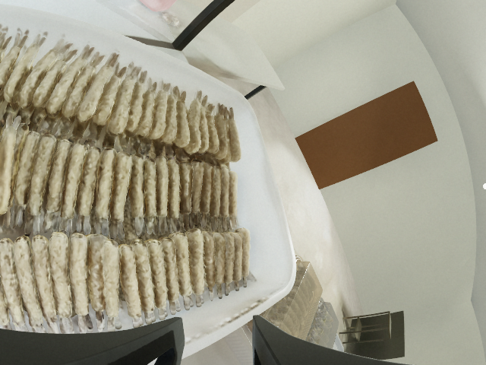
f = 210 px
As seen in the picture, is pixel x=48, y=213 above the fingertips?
Yes
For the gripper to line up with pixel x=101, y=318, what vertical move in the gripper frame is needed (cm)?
5 down
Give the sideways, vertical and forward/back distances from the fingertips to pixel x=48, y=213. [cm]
16 left, 4 up, 5 forward
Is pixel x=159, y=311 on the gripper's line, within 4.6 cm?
No
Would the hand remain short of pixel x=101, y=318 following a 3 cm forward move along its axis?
Yes
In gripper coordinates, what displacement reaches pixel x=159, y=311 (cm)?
7 left, 6 down, 11 forward
